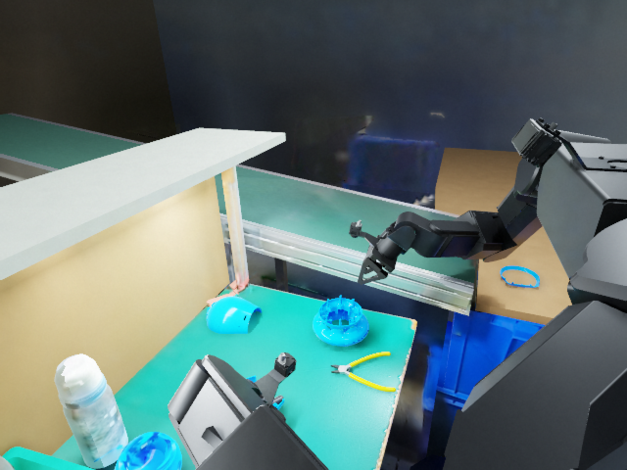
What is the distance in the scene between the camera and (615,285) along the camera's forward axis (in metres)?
0.309

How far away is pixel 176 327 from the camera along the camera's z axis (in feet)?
3.371

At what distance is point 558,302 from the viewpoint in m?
1.112

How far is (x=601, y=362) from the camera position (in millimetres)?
280

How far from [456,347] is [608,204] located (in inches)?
36.07

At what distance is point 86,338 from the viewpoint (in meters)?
0.767

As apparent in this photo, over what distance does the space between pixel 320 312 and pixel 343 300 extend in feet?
0.249

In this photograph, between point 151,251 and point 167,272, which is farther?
point 167,272

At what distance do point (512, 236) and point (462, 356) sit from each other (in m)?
0.513

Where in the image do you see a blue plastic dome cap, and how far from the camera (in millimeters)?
(225, 322), 1022 millimeters

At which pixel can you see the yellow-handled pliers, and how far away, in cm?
(342, 368), 89.5 cm

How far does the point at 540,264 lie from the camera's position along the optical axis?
4.256 feet

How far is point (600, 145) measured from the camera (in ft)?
1.893

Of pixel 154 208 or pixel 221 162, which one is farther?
pixel 154 208

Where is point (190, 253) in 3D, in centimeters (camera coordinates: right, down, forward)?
(-33.1, 4.9, 103.9)

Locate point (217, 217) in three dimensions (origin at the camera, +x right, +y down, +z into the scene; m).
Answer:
(-0.283, -0.050, 1.132)

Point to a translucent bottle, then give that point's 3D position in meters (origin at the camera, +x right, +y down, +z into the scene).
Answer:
[99,420], at (-0.362, 0.314, 0.654)

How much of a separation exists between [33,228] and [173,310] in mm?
572

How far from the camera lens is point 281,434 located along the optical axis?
0.306 metres

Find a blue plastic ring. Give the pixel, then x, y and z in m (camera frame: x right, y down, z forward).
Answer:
(357, 310), at (0.114, 0.199, 1.013)

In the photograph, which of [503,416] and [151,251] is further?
[151,251]
